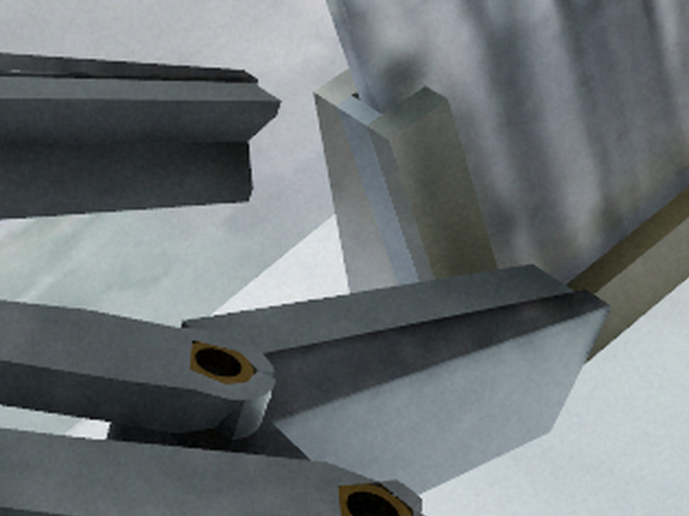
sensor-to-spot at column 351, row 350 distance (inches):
4.3
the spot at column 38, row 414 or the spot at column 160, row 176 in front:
spot at column 160, row 176
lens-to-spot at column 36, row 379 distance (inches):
3.1
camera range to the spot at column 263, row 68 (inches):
59.6
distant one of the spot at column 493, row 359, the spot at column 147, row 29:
spot at column 147, row 29
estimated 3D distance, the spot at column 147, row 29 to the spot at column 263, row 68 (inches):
9.0
